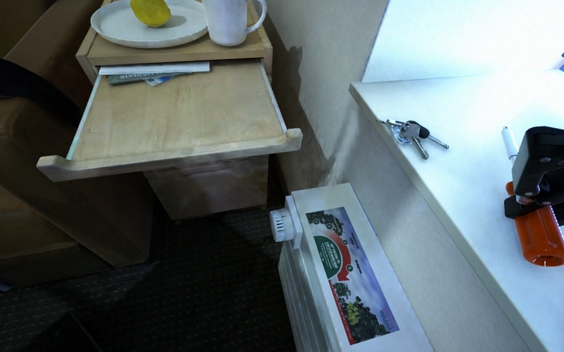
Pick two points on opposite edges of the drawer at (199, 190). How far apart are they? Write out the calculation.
Actual size ≈ 38.3 cm
Opposite edges: (157, 196), (267, 181)
Size in the image = √((267 - 157)² + (196 - 181)²) = 111 px
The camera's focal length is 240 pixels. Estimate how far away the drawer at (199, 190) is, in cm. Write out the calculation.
Depth = focal length × actual size / size in the image = 240 × 38.3 / 111 = 82.8 cm
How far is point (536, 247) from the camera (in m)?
0.210
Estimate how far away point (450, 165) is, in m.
0.305
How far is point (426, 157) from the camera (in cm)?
30.5
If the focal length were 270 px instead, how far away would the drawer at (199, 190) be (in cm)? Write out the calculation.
Depth = focal length × actual size / size in the image = 270 × 38.3 / 111 = 93.2 cm
